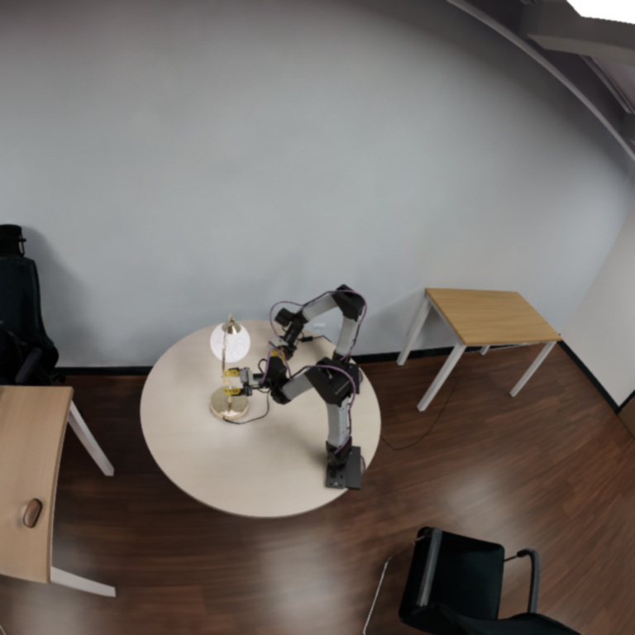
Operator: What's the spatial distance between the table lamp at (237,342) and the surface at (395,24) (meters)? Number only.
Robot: 1.661
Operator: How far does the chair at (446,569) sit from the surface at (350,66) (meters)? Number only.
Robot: 2.367
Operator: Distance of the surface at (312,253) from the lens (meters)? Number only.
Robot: 1.890
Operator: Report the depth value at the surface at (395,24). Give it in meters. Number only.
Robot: 1.114
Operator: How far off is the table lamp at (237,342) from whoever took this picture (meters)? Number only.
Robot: 1.042
